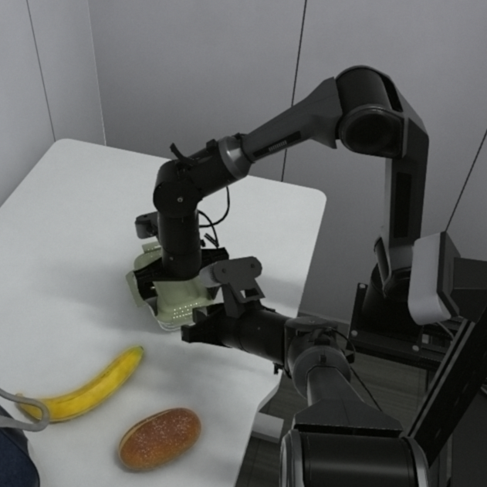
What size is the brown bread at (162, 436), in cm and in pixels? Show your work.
Real size ≈ 11.8 cm
Endpoints: (120, 458), (199, 418)
Size in the image = √((199 − 120)² + (458 − 418)²) = 89 px
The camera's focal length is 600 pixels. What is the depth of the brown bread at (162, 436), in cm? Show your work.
Depth = focal length × real size ÷ size in the image = 600 × 11.8 ÷ 89 = 79.6 cm
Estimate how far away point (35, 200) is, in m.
1.200
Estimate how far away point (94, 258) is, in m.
1.088
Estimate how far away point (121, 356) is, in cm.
90.4
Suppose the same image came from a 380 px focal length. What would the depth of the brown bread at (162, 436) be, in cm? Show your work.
Depth = focal length × real size ÷ size in the image = 380 × 11.8 ÷ 89 = 50.4 cm
